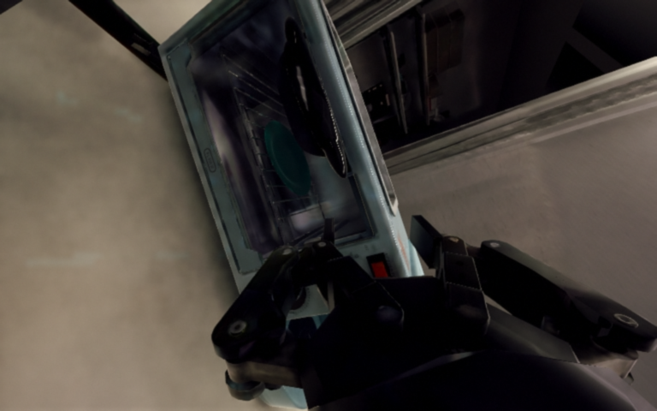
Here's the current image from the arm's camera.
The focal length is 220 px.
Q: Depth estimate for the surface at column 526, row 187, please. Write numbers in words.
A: One hundred one centimetres
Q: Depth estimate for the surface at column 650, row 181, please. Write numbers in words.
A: Eighty-four centimetres
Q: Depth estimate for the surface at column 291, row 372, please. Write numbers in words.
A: Seven centimetres
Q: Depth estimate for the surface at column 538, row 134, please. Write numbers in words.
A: One hundred five centimetres
